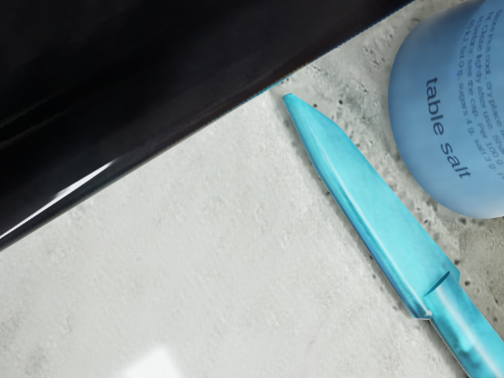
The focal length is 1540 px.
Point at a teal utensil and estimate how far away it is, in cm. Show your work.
Pixel: (491, 352)
Edge pixels: (452, 353), (490, 324)
Size in the image = √((490 - 452)² + (353 - 324)²) = 48 px
Physical size ≈ 1.8 cm
Depth = focal length · physical size / size in the image = 1540 · 1.8 / 48 = 57.8 cm
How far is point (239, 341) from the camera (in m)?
0.54
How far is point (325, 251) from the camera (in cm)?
56.1
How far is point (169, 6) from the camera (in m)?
0.49
